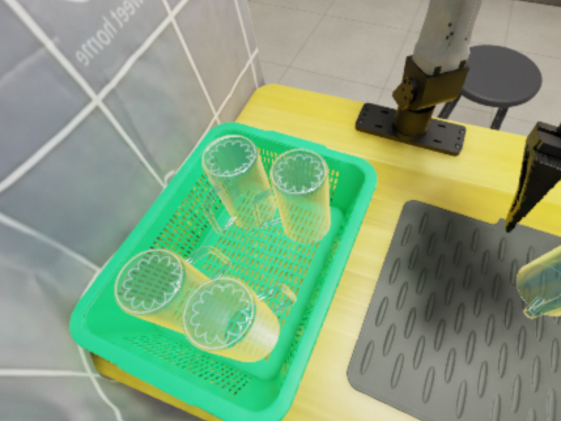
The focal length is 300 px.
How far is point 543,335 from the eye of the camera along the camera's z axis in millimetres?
336

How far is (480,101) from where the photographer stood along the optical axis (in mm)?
944

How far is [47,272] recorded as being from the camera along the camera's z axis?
0.378 m

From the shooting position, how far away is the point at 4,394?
0.852ft

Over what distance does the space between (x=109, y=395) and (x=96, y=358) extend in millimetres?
86

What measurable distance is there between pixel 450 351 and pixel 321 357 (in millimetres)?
170

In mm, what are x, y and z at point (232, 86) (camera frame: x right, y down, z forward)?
(-80, -227, 587)

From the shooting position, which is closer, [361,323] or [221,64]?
[361,323]

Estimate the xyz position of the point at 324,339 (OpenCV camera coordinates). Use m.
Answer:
(0.065, 0.176, 0.388)

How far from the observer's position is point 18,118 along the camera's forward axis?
1.002 ft

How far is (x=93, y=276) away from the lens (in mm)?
436

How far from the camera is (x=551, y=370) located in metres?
0.315

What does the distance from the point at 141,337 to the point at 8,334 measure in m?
0.119

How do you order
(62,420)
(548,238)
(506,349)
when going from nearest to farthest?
1. (62,420)
2. (506,349)
3. (548,238)

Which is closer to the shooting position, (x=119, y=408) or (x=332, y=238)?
(x=119, y=408)

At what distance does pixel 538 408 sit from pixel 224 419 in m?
0.362

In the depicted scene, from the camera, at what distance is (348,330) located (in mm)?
388
